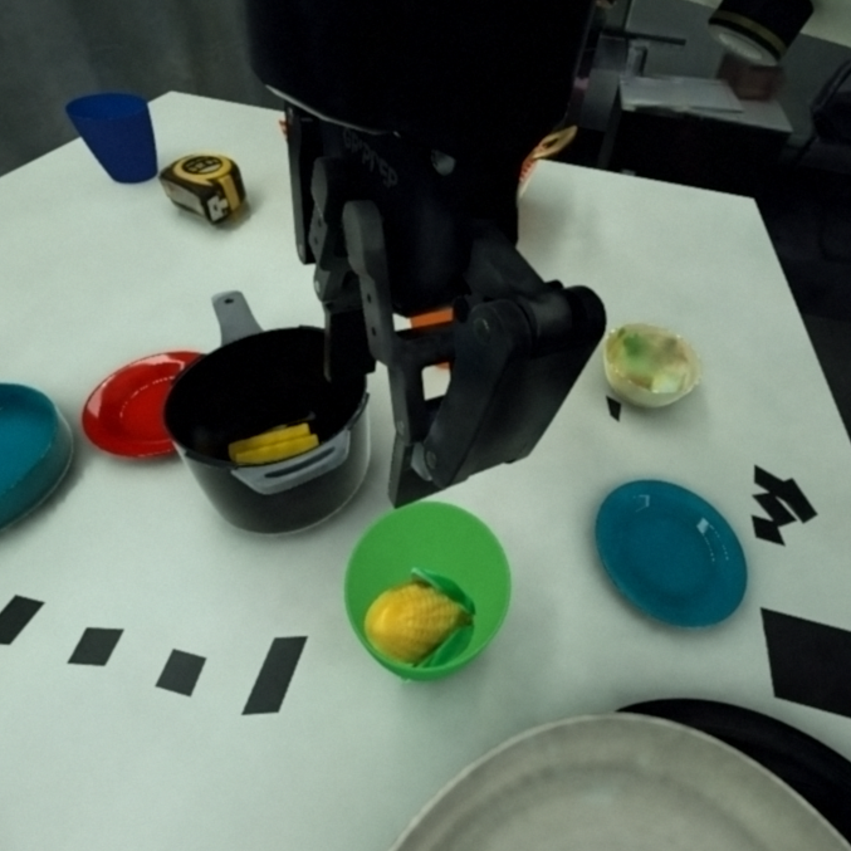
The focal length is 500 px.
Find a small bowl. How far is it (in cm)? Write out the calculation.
Pixel: (636, 377)
Edges: (604, 365), (702, 365)
Size in pixels = 702 - 604 = 98 px
Real size ≈ 8.3 cm
Depth = focal length · real size / size in pixels = 500 · 8.3 / 98 = 42.3 cm
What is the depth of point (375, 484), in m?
0.35
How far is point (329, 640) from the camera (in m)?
0.28
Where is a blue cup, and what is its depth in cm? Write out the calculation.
Pixel: (111, 135)
Edges: (103, 93), (123, 183)
Size in pixels = √((123 - 103)² + (183 - 93)²) = 92 px
Real size ≈ 10.1 cm
Depth = focal length · real size / size in pixels = 500 · 10.1 / 92 = 54.9 cm
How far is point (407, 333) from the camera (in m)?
0.14
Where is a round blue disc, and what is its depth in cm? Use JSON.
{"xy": [660, 521], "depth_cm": 35.2}
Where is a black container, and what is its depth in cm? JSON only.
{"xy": [268, 384], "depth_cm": 36.4}
